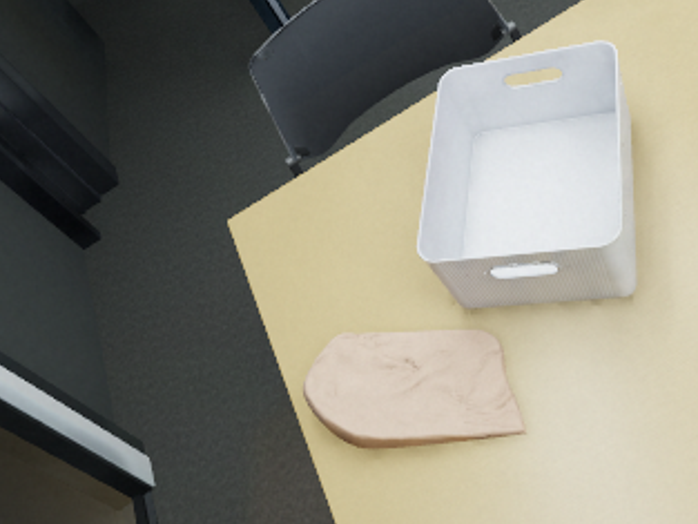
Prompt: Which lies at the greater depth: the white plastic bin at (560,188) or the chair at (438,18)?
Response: the chair

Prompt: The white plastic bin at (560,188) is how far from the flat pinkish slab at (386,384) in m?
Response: 0.43 m

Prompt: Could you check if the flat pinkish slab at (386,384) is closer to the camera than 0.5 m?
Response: no

